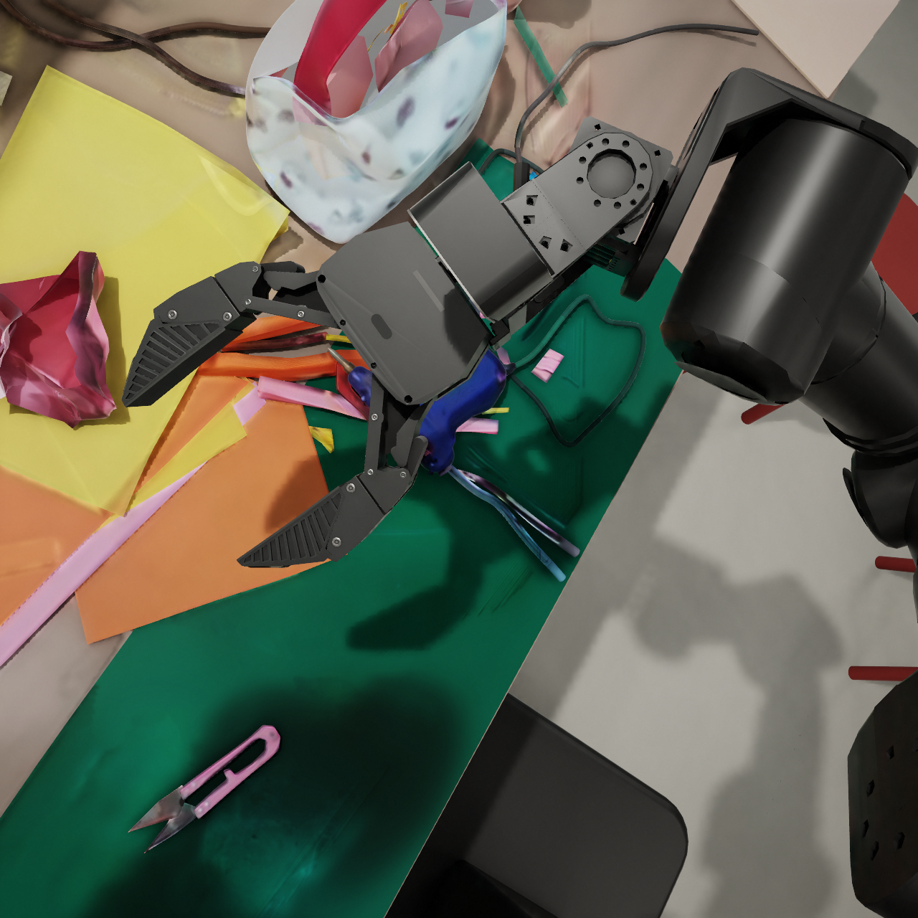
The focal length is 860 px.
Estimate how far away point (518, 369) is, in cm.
78.5
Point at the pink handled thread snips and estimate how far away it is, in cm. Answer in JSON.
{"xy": [167, 807], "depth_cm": 63.1}
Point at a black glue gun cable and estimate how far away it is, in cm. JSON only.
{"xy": [642, 350], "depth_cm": 82.4}
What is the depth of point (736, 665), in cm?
167.5
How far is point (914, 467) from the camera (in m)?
0.552
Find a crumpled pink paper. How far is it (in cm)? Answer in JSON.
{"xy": [57, 359], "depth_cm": 63.1}
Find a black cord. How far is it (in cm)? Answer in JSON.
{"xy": [711, 26], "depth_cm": 91.0}
